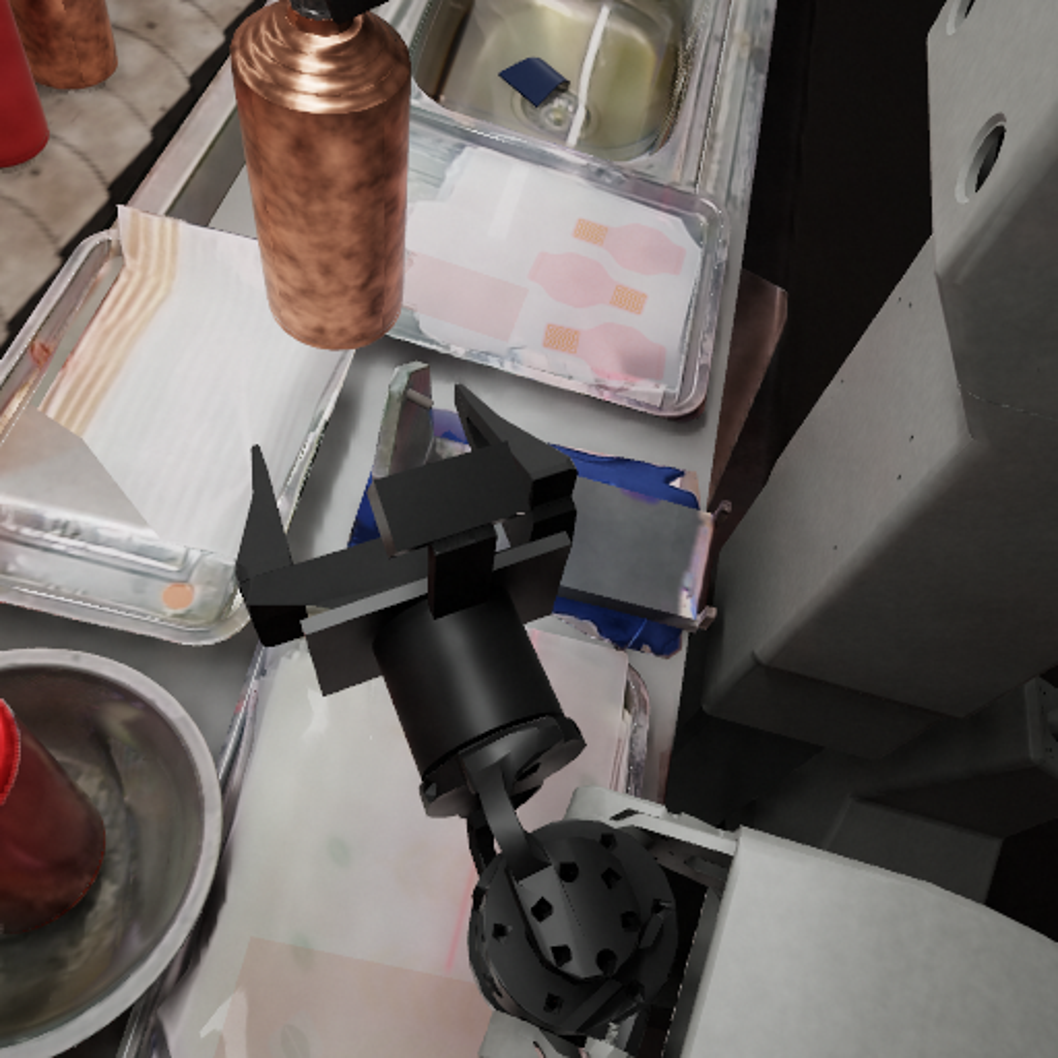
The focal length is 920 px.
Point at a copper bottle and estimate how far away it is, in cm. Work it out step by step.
Pixel: (356, 137)
Edge pixels: (247, 175), (407, 175)
Apparent size = 407 - 247 = 160 px
Physical size ≈ 7.6 cm
Depth = focal length * physical size / apparent size = 920 * 7.6 / 160 = 43.7 cm
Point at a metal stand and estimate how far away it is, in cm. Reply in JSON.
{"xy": [635, 556], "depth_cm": 66.1}
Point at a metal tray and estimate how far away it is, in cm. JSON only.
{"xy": [424, 184], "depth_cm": 83.9}
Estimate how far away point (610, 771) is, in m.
0.573
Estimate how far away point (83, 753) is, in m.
0.537
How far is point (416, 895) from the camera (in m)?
0.519
